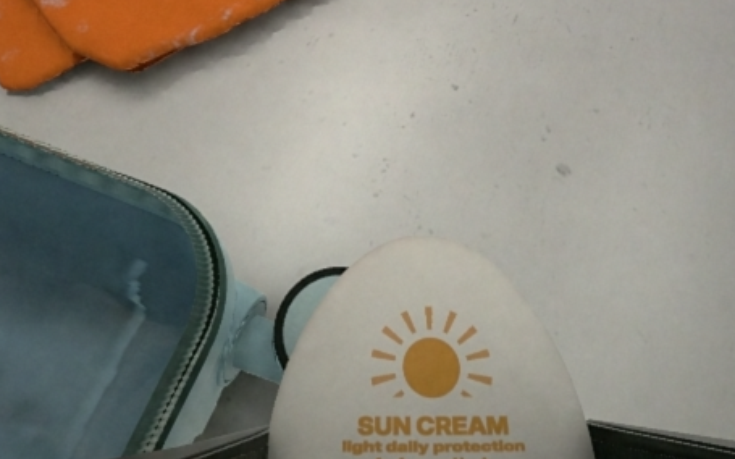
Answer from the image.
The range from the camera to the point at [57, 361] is twenty-five centimetres.
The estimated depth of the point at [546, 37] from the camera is thirty-one centimetres.
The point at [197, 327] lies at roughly fifteen centimetres from the camera.
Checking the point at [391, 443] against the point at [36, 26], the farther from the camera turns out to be the point at [36, 26].
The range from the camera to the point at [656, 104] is twenty-nine centimetres.
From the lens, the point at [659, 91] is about thirty centimetres away.
